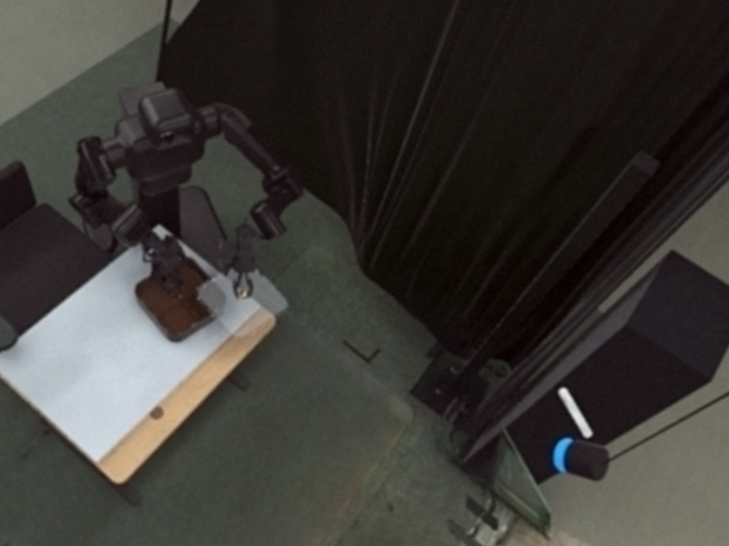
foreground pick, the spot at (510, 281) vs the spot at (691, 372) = spot at (691, 372)
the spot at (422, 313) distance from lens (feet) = 10.5
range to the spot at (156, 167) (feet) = 7.1
